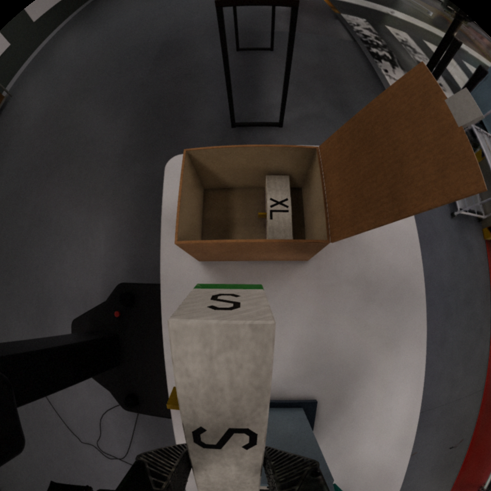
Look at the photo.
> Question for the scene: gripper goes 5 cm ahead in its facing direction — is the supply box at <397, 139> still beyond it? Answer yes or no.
No
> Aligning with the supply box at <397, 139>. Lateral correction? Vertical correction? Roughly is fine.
The end effector points straight at the supply box at <397, 139> after shifting 18 cm right and 27 cm up.
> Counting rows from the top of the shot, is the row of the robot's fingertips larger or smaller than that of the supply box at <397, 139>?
The row number is larger for the robot's fingertips.
